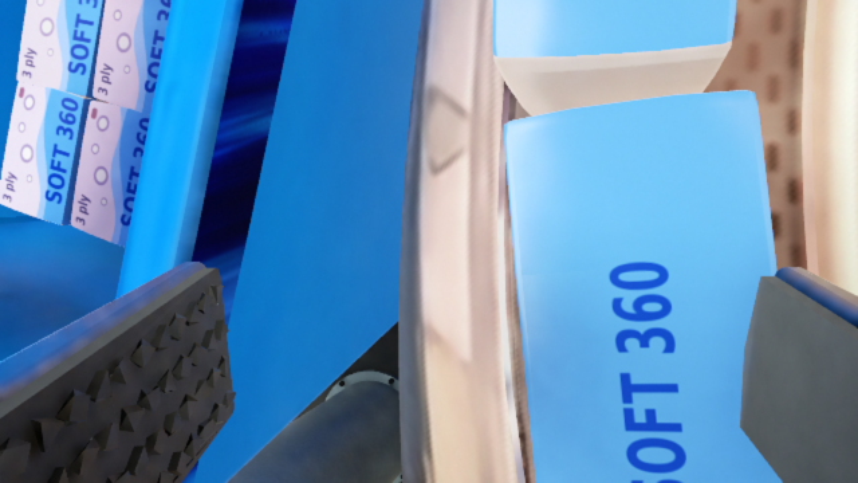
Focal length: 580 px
The left/right displacement of pixel (424, 401) relative to the tool tip is 2.0 centimetres to the left.
To be level with pixel (424, 401), the gripper must still advance 13.8 centimetres.
To face pixel (503, 401) head-on, the hand should translate 1.2 centimetres to the right and 7.9 centimetres down.
The left/right gap between the gripper fingers and pixel (335, 157) measures 7.9 centimetres to the left.
Pixel (503, 401) lies ahead of the gripper tips, along the gripper axis, by 12.0 centimetres.
Measured along the approach axis, the fingertips are short of pixel (335, 157) by 24.1 centimetres.
